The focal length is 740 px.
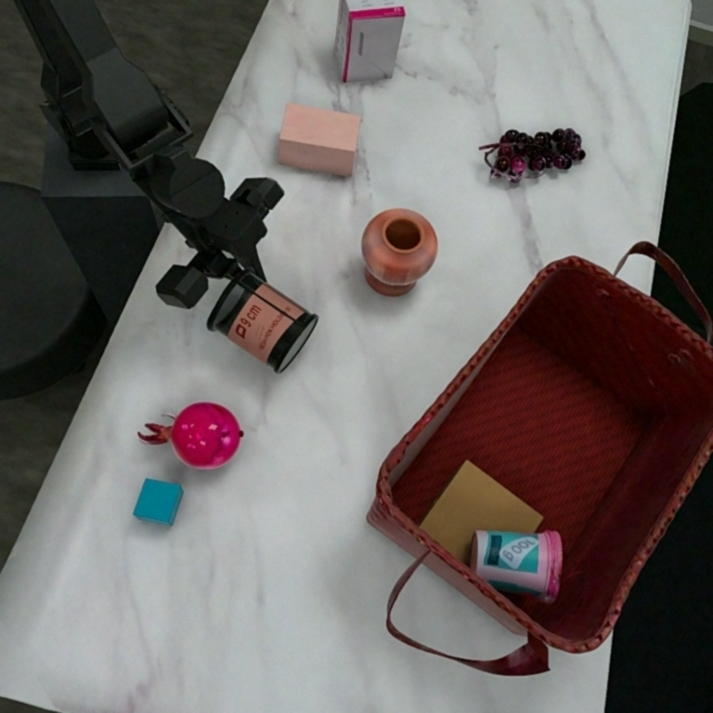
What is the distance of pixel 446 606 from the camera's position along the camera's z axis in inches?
33.32

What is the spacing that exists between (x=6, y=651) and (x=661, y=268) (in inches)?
47.77

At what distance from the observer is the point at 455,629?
2.751ft

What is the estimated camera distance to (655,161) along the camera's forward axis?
3.610 feet

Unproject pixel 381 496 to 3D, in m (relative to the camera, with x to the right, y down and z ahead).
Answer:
(0.023, 0.133, 0.705)

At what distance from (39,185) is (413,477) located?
1353 millimetres

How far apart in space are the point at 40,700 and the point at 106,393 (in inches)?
13.43

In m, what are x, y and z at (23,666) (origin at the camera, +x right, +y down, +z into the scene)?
(-0.353, 0.328, 0.783)

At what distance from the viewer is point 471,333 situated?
0.971m

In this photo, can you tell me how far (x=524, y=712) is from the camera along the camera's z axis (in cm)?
81.5

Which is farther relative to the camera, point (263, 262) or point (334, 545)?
point (263, 262)

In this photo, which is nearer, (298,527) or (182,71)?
(298,527)

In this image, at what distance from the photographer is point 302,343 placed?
0.916 meters

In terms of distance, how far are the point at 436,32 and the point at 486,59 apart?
8.8cm

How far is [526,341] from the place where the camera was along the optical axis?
971 millimetres

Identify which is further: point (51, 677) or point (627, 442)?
point (627, 442)

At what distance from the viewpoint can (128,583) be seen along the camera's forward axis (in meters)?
0.822
